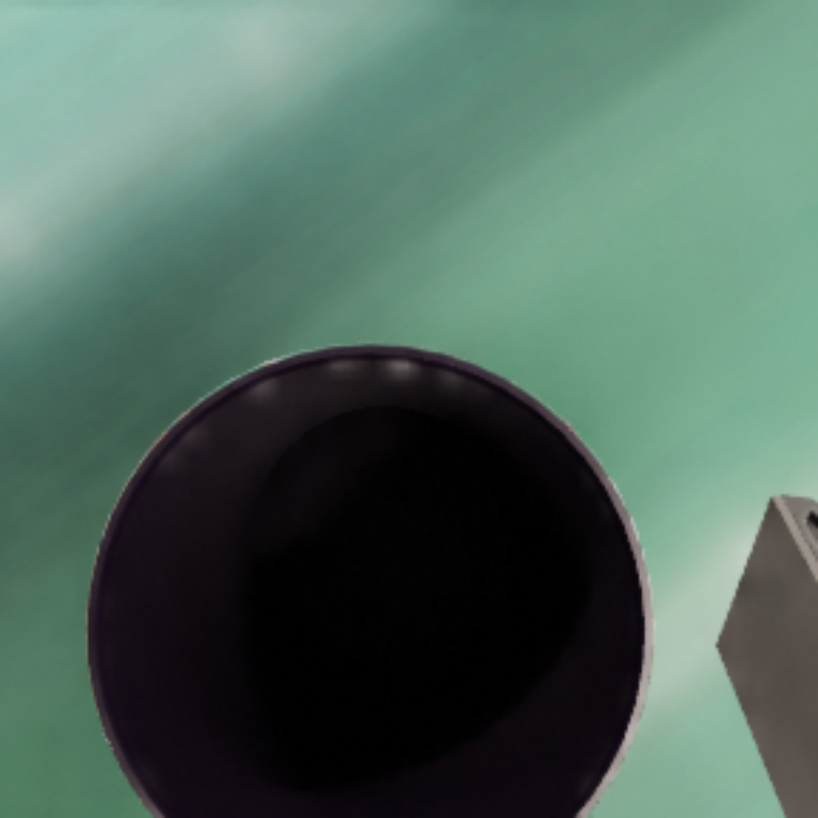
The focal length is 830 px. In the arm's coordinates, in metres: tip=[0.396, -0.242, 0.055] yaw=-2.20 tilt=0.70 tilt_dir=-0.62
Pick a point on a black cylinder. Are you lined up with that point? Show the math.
Black cylinder: pixel (410, 589)
Spot straight below the gripper: (371, 465)
Offset right in the picture ≈ 0.008 m
Offset up in the picture ≈ -0.026 m
Picture right, in the arm's axes = (cos(yaw), sin(yaw)) = (cos(-2.20), sin(-2.20)) = (-0.589, -0.808)
Picture up, in the arm's axes = (-sin(yaw), cos(yaw)) = (0.808, -0.589)
Move = offset right * picture right + offset up * picture up = 0.008 * (-0.589, -0.808) + (-0.026) * (0.808, -0.589) = (-0.026, 0.009) m
New position = tip + move = (0.396, -0.242) + (-0.026, 0.009) = (0.370, -0.233) m
Length of the move = sqrt((-0.026)^2 + 0.009^2) = 0.028 m
Lined up (within 0.02 m)? 0.028 >= 0.02, so no
